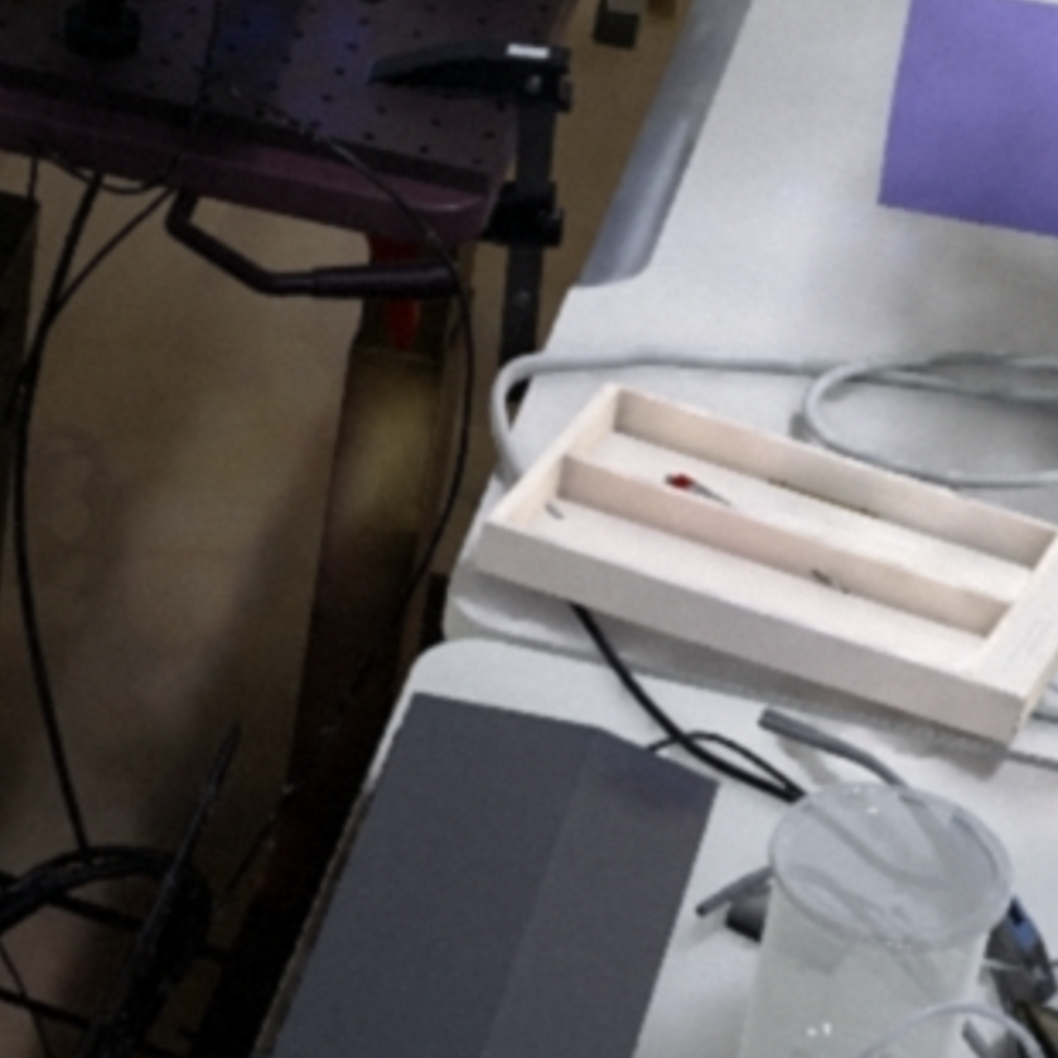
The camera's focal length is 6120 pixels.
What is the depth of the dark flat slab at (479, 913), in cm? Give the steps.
Real size ≈ 14.6 cm
Opposite edges: (344, 870), (658, 970)
Size in the image = √((658 - 344)² + (970 - 870)²) = 330 px
Distance from the camera = focal length × real size / size in the image = 6120 × 14.6 / 330 = 270.8 cm
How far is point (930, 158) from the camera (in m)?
3.433
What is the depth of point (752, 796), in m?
2.911
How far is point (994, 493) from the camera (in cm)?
316.7
